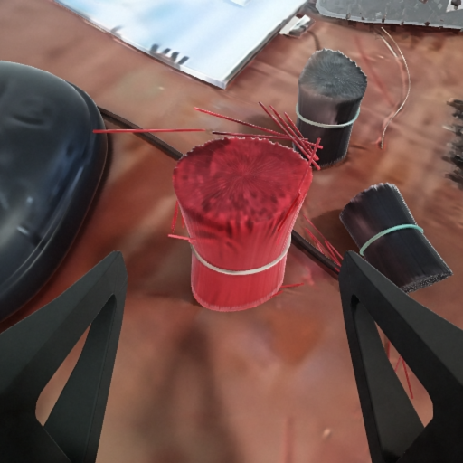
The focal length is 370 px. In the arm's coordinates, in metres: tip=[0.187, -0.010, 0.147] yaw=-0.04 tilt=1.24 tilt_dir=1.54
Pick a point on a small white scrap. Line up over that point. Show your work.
Small white scrap: at (307, 23)
Spot straight below the gripper: (235, 331)
Offset right in the picture ≈ 0.068 m
Offset up in the picture ≈ 0.286 m
Picture right, in the arm's axes = (cos(yaw), sin(yaw)) = (cos(-0.04), sin(-0.04)) = (0.999, -0.040)
Picture up, in the arm's axes = (-sin(yaw), cos(yaw)) = (0.040, 0.999)
Move = offset right * picture right + offset up * picture up = 0.068 * (0.999, -0.040) + 0.286 * (0.040, 0.999) = (0.079, 0.283) m
Target = tip + move = (0.187, -0.010) + (0.079, 0.283) = (0.266, 0.273) m
Length of the move = sqrt(0.079^2 + 0.283^2) = 0.294 m
Lined up before the move (within 0.02 m)? 0.294 >= 0.02, so no
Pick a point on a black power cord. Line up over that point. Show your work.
Black power cord: at (296, 237)
Spot straight below the gripper: (235, 331)
Offset right in the picture ≈ 0.039 m
Offset up in the picture ≈ 0.058 m
Picture right, in the arm's axes = (cos(yaw), sin(yaw)) = (cos(-0.04), sin(-0.04)) = (0.999, -0.040)
Picture up, in the arm's axes = (-sin(yaw), cos(yaw)) = (0.040, 0.999)
Move = offset right * picture right + offset up * picture up = 0.039 * (0.999, -0.040) + 0.058 * (0.040, 0.999) = (0.041, 0.056) m
Target = tip + move = (0.187, -0.010) + (0.041, 0.056) = (0.228, 0.046) m
Length of the move = sqrt(0.041^2 + 0.056^2) = 0.069 m
Lined up before the move (within 0.02 m)? 0.069 >= 0.02, so no
